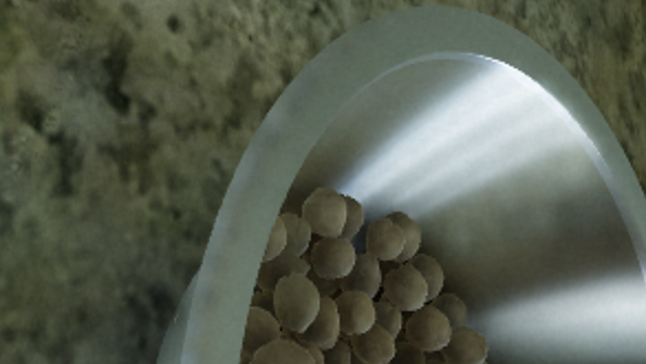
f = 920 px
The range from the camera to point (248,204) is 11.1 centimeters.
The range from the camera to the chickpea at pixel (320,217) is 17.0 centimeters.
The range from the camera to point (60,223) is 14.7 centimeters.
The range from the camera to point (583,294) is 20.2 centimeters.
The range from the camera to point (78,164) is 15.1 centimeters.
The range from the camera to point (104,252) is 15.3 centimeters.
